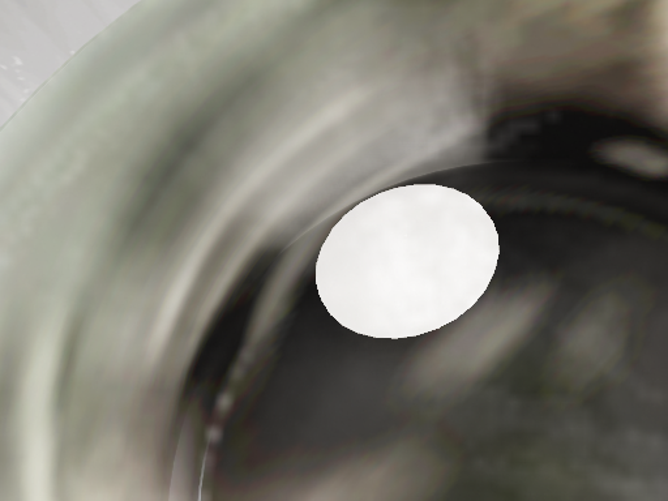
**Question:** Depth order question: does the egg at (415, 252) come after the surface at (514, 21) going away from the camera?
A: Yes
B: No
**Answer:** A

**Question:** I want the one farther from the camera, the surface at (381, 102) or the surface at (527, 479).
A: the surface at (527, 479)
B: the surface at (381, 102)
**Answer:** A

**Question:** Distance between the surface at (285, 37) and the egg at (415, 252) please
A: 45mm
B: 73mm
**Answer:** B

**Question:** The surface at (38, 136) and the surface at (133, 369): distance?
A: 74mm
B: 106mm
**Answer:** A

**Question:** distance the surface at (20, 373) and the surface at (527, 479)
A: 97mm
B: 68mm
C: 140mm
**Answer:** C

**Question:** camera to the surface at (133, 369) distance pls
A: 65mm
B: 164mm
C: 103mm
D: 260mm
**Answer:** B

